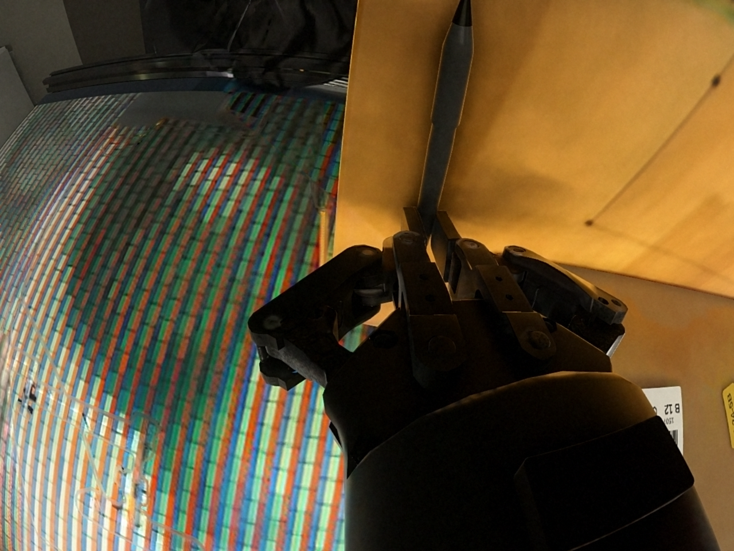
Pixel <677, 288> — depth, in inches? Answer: Approximately 6.9 inches
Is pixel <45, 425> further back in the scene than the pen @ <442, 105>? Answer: Yes
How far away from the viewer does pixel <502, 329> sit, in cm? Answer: Approximately 8.7 centimetres
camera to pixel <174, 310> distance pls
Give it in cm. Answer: Approximately 55.8 centimetres
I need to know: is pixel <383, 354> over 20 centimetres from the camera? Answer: No
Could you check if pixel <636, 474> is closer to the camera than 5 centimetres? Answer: Yes
